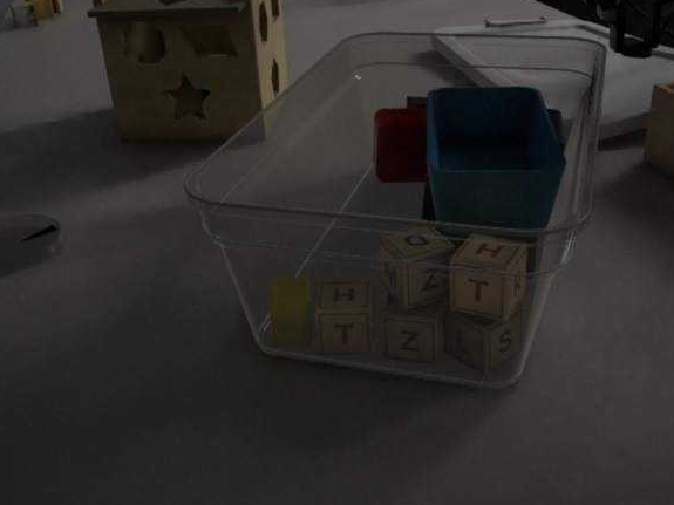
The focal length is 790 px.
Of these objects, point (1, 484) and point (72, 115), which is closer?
point (1, 484)

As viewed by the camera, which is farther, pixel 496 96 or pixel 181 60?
pixel 181 60

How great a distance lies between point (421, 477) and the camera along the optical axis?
14.01 inches

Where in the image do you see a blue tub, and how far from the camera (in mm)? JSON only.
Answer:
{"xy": [508, 178], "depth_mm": 440}

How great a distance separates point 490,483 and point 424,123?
315 mm

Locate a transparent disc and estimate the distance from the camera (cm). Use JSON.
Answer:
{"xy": [36, 239], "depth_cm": 57.5}

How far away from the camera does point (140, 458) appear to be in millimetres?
375

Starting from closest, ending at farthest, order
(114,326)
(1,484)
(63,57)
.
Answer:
(1,484) < (114,326) < (63,57)

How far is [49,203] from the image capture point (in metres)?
0.63

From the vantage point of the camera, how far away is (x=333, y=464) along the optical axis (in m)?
0.37

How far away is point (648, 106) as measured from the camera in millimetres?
684

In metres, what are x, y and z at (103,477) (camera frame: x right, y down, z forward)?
(-0.108, 0.104, 0.366)

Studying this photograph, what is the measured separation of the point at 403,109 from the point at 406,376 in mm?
269

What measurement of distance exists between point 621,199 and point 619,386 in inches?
8.67

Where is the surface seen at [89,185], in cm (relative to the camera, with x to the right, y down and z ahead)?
(-20.6, -5.6, 65.8)

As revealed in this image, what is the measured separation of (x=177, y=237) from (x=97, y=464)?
0.738 feet

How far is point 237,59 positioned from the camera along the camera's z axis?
68.8 cm

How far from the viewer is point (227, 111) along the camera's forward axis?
0.71m

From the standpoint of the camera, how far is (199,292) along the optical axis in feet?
1.65
